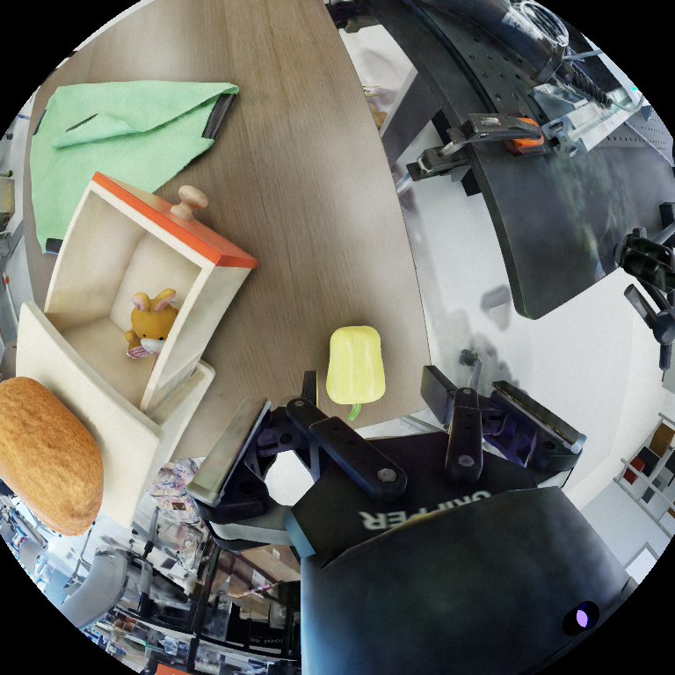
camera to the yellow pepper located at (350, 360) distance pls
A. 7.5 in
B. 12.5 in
A
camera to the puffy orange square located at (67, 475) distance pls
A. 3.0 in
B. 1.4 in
A
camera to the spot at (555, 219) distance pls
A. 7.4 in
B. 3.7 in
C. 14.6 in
A
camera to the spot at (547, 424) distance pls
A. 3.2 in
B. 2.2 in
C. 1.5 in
A
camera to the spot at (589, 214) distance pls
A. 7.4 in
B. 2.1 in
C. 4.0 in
A
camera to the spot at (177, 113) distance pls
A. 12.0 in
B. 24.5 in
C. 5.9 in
C
